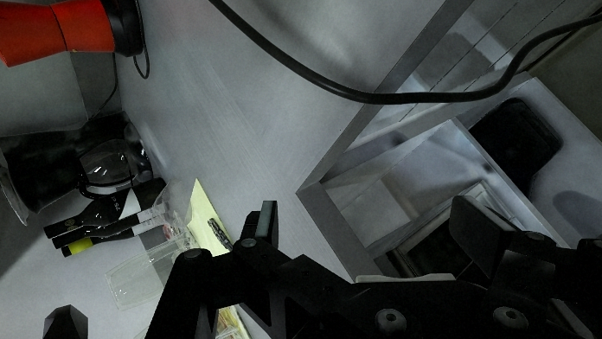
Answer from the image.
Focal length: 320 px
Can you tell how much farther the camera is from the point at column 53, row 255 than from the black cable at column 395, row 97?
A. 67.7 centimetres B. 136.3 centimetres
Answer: A. 67.7 centimetres
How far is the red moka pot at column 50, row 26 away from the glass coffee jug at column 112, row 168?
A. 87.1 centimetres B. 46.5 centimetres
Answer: B. 46.5 centimetres
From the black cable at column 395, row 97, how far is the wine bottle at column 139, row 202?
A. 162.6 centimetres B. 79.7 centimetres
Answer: B. 79.7 centimetres
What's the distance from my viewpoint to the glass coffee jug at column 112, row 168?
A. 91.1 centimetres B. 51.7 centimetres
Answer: A. 91.1 centimetres
